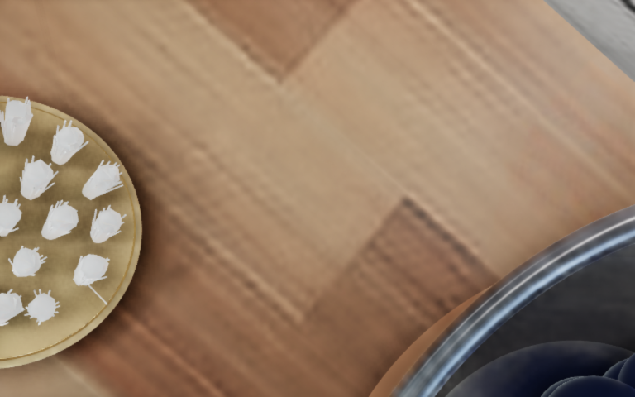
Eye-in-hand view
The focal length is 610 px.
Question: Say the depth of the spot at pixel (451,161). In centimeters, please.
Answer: 11.5 centimeters

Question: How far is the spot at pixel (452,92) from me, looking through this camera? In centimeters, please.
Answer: 11.6 centimeters

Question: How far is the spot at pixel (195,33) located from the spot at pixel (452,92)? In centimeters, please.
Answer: 4.9 centimeters

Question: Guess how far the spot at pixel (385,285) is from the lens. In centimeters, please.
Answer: 11.1 centimeters

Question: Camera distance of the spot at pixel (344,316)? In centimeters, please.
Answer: 10.9 centimeters

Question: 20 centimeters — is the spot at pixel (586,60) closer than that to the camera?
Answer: Yes

